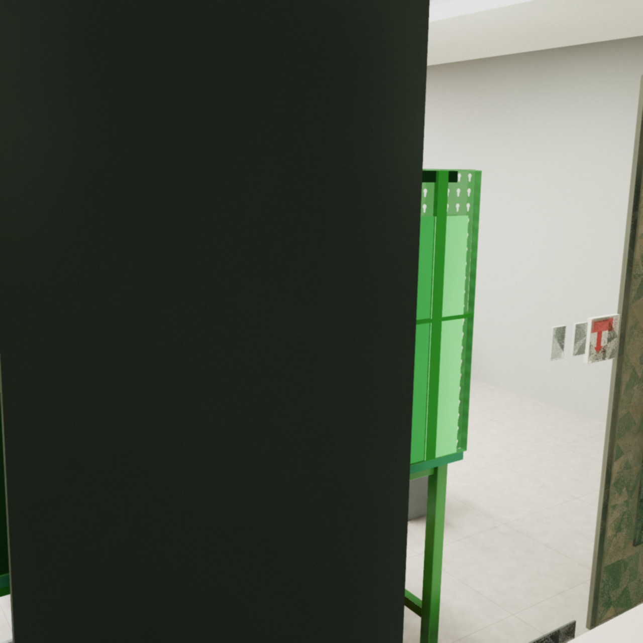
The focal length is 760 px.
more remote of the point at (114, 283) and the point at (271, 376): point at (271, 376)
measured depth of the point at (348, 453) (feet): 7.7
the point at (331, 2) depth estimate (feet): 6.6
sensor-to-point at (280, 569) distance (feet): 7.4
